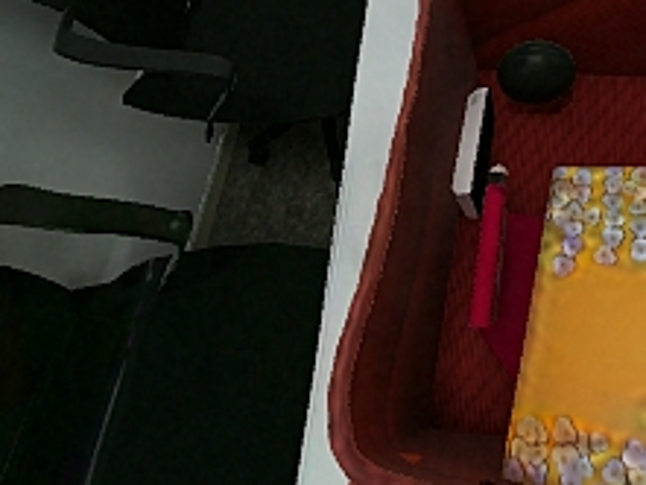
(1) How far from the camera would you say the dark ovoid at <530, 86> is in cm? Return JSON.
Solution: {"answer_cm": 34}
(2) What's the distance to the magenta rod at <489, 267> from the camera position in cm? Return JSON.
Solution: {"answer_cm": 30}
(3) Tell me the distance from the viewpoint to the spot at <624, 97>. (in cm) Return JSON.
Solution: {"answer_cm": 35}
